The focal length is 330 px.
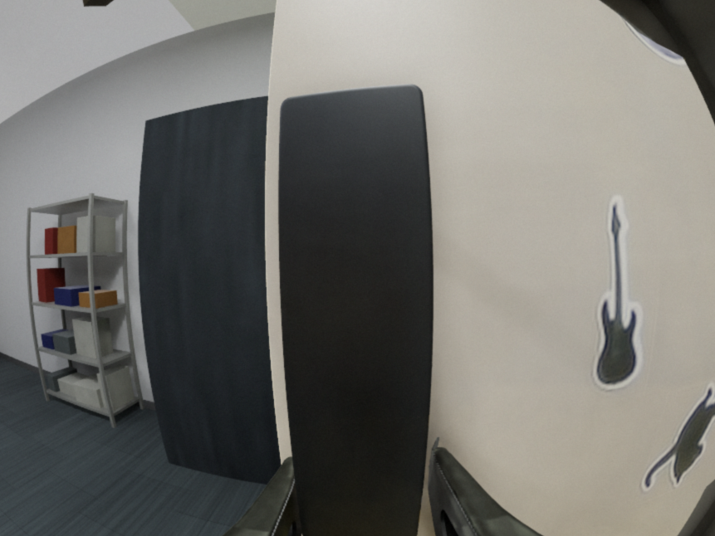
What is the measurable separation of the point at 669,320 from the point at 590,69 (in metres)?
0.093

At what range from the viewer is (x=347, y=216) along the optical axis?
61mm

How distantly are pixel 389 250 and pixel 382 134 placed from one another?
0.88 inches

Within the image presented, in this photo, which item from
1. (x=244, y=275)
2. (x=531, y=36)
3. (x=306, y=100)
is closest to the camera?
(x=306, y=100)

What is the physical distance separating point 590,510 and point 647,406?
0.163 ft

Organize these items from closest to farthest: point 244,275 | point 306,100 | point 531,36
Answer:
point 306,100, point 531,36, point 244,275

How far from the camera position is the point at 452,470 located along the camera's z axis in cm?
7.2

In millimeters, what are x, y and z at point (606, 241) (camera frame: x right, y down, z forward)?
(79, -8, 83)

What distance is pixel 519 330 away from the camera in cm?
9.0

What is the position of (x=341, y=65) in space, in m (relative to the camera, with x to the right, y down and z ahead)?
(-0.005, -0.067, 0.095)

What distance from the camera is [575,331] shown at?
0.086 m

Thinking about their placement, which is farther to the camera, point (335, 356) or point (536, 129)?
point (536, 129)

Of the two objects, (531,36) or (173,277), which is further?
(173,277)

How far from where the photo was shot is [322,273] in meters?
0.063

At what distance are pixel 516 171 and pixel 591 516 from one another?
0.469 feet

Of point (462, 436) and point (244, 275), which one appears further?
point (244, 275)

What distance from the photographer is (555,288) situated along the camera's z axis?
87 millimetres

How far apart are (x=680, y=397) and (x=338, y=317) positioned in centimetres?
13.9

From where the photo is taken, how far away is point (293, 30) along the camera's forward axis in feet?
0.319

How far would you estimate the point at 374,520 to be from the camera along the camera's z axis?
0.063 m

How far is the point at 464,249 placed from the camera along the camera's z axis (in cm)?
9.2

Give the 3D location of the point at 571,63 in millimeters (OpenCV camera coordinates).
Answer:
(75, -70, 81)

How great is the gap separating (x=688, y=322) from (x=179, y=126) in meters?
1.971
